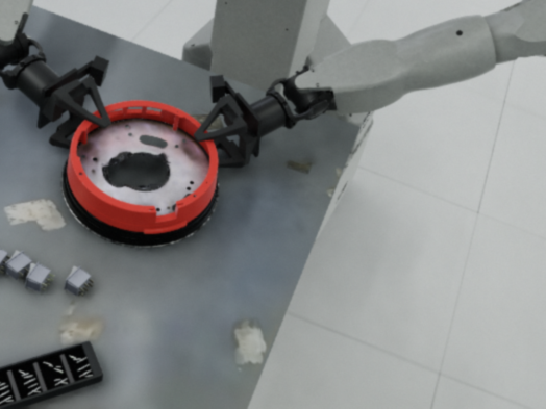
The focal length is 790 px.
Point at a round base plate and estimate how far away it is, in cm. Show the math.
Position in the image: (113, 210)
Edge pixels: (61, 174), (216, 174)
Apparent span = 216 - 61 = 155 px
True span ≈ 22.9 cm
Depth = focal length · true span / apparent span = 790 · 22.9 / 155 = 116.7 cm
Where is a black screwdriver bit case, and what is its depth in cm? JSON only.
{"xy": [60, 369], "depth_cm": 98.4}
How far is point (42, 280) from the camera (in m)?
1.057
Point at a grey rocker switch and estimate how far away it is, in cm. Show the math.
Position in the image: (80, 283)
Edge pixels: (72, 293), (85, 271)
Apparent span = √((85 - 72)² + (293 - 271)²) = 26 px
True span ≈ 3.4 cm
Depth = focal length · true span / apparent span = 790 · 3.4 / 26 = 103.3 cm
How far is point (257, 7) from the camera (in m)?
1.560
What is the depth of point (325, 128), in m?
1.452
